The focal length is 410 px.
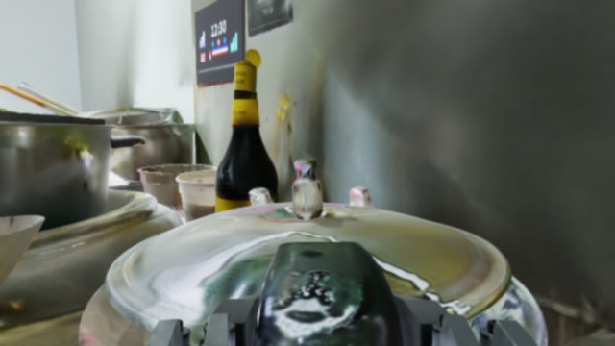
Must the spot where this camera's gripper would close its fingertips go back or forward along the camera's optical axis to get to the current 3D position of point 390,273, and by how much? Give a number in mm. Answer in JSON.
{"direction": "forward", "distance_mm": 31}

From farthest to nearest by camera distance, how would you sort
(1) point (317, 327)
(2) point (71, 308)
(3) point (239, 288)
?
(2) point (71, 308) → (3) point (239, 288) → (1) point (317, 327)

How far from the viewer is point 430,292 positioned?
21.1 cm

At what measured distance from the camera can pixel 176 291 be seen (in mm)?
216

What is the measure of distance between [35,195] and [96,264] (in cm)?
12.2

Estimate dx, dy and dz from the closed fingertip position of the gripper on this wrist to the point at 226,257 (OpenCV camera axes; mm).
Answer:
(-55, -8, 48)

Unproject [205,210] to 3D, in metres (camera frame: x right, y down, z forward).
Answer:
(-0.168, 0.061, 0.674)

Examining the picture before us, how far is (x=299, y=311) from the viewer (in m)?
0.149

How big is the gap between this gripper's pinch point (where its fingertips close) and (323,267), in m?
0.015

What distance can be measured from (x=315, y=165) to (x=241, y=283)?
4.40 inches

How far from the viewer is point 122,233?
0.501 metres

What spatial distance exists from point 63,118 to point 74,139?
0.096ft

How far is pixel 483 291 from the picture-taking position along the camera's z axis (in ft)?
0.714

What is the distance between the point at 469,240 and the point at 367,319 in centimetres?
17.6

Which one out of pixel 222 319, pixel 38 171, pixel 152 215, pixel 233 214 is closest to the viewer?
pixel 222 319

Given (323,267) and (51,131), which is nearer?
(323,267)

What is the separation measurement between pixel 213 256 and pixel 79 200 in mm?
374

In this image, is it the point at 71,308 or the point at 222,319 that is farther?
the point at 71,308

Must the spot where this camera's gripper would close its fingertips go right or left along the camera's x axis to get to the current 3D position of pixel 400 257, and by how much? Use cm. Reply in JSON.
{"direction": "right", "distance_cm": 4.6}

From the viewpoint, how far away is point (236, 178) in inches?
21.37

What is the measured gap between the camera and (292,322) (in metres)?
0.143

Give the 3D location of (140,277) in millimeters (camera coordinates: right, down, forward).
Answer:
(-98, 61, 240)

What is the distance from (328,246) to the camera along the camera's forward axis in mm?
215

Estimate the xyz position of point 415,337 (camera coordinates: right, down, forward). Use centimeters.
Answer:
(3.6, 5.4, 13.5)

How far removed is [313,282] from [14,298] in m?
0.375

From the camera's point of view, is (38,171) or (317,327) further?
(38,171)

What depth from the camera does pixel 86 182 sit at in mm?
537
